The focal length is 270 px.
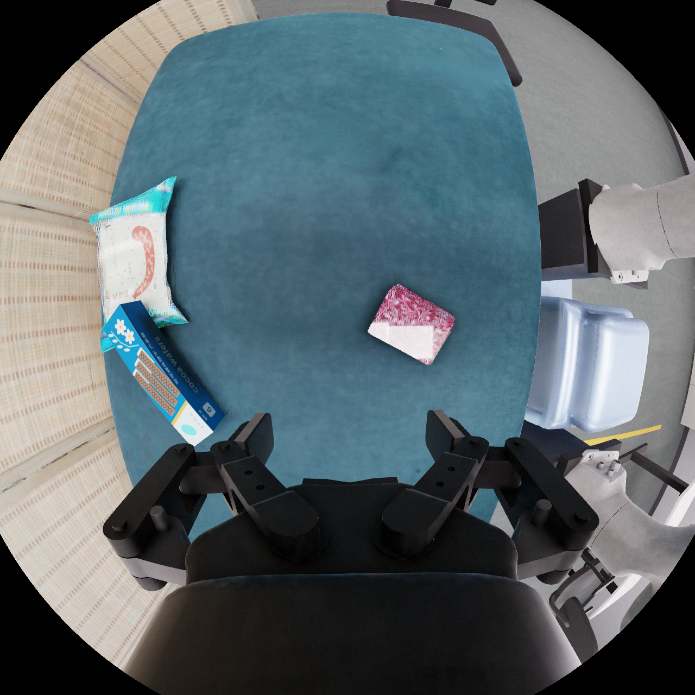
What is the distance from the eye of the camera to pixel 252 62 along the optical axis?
258mm

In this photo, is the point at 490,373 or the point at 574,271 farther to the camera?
the point at 574,271

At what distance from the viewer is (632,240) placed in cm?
21.8

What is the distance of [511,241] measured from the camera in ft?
1.028

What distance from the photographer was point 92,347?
409 millimetres

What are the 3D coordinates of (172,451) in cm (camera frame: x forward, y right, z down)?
(8.8, -7.0, 4.2)

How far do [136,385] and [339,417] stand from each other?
33.0cm

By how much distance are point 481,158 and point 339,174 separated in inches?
8.31

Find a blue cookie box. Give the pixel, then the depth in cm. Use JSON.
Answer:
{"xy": [202, 414], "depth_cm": 30.5}

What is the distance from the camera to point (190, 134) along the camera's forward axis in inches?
11.09

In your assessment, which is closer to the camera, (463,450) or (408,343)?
(463,450)

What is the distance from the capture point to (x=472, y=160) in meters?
0.295

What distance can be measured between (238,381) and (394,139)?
1.291ft

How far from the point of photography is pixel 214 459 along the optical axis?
0.292 feet

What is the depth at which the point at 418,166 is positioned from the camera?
298mm

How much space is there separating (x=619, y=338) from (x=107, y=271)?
83.2 cm

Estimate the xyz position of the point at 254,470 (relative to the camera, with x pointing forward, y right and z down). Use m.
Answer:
(0.074, -0.029, 0.038)

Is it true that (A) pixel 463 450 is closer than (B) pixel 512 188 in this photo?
Yes
